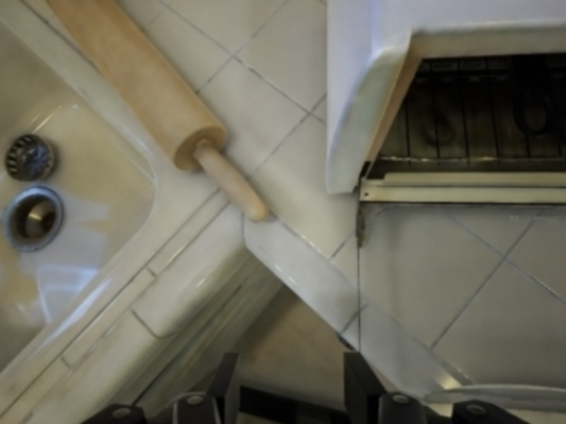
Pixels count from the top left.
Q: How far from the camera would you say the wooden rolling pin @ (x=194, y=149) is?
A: approx. 297 mm
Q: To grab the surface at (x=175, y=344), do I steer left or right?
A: left
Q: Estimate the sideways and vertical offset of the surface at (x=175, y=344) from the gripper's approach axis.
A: left 144 mm; down 84 mm
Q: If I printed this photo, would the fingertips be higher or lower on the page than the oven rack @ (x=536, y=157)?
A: lower
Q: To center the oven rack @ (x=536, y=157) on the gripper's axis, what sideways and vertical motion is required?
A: right 175 mm; up 115 mm
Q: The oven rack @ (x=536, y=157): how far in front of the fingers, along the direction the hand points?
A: approx. 79 mm
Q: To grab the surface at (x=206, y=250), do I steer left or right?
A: left
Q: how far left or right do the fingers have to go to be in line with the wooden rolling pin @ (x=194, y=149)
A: left 83 mm
